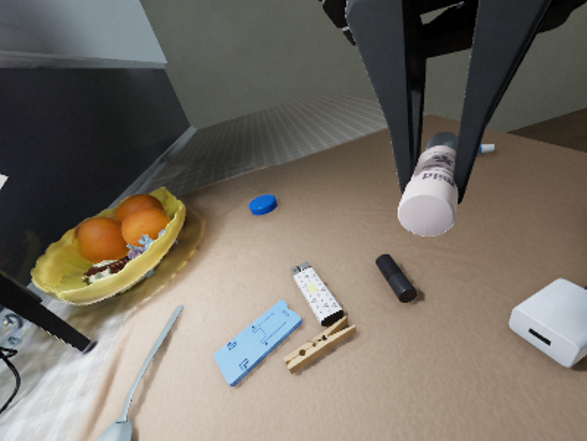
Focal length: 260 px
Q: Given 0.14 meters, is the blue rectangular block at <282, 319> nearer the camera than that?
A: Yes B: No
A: B
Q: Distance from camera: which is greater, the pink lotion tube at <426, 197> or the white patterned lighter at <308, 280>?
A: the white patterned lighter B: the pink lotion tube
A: A
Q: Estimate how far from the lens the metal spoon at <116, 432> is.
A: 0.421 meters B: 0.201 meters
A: B
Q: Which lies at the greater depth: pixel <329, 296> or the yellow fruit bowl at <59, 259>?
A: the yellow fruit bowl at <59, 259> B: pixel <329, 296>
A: A
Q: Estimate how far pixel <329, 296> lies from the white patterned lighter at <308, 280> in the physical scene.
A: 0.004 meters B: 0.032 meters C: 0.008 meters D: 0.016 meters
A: B
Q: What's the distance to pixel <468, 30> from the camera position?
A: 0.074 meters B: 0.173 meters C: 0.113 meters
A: C
